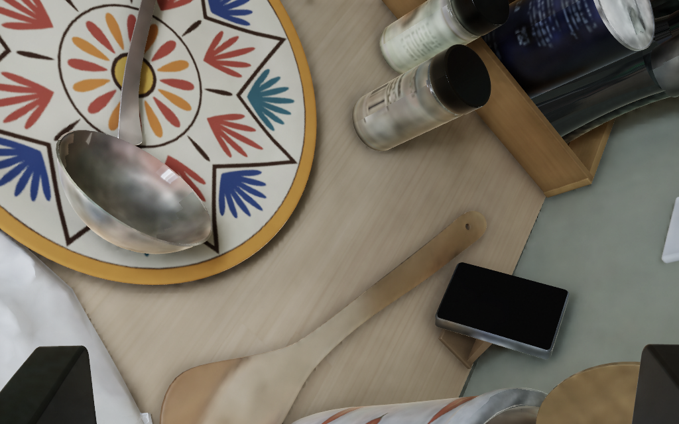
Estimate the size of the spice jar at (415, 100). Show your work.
Real span ≈ 11.1 cm
Opposite edges: (355, 131), (485, 66)
Span in pixels = √((485 - 355)² + (131 - 66)²) = 145 px
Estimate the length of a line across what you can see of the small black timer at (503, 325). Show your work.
Real span ≈ 9.0 cm
Opposite edges: (438, 308), (556, 339)
Span in pixels = √((556 - 438)² + (339 - 308)²) = 122 px
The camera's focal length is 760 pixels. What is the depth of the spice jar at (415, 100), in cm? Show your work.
Distance = focal length · real span / span in pixels = 760 · 11.1 / 145 = 58.2 cm
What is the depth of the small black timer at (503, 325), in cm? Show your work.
Distance = focal length · real span / span in pixels = 760 · 9.0 / 122 = 56.1 cm
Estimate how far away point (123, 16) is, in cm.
48.5
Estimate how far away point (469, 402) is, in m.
0.368
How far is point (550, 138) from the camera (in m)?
0.678
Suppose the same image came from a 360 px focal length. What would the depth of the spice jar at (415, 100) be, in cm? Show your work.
Distance = focal length · real span / span in pixels = 360 · 11.1 / 145 = 27.6 cm
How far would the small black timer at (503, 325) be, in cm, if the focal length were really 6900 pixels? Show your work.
Distance = focal length · real span / span in pixels = 6900 · 9.0 / 122 = 509.0 cm
